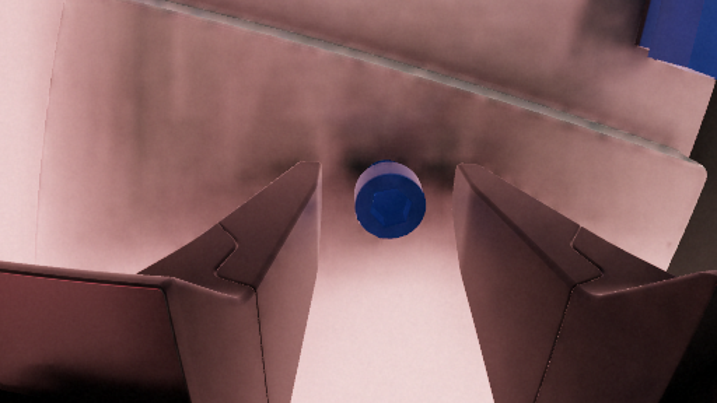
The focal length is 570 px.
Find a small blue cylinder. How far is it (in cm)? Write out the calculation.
Location: (390, 206)
Endpoints: (354, 199), (425, 199)
Size in pixels = 425 - 354 = 71 px
True size ≈ 1.3 cm
Depth = focal length × true size / size in pixels = 570 × 1.3 / 71 = 10.4 cm
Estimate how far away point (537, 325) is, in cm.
7.0
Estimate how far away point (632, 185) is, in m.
0.116
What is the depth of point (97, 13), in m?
0.107
